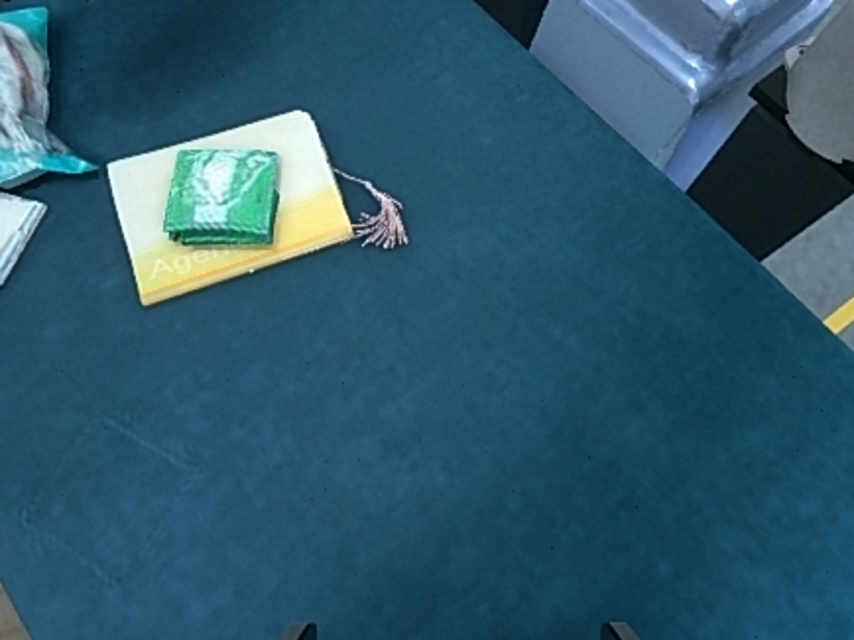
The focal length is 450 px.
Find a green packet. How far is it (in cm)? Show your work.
Position in the image: (241, 193)
Edge pixels: (169, 189), (273, 193)
Size in pixels = sqrt((273 - 169)^2 + (193 - 189)^2) = 104 px
True size: about 9.8 cm
Depth = focal length * true size / size in pixels = 450 * 9.8 / 104 = 42.4 cm
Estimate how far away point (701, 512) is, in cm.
38.8
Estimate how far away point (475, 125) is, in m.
0.49
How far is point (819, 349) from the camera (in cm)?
42.5
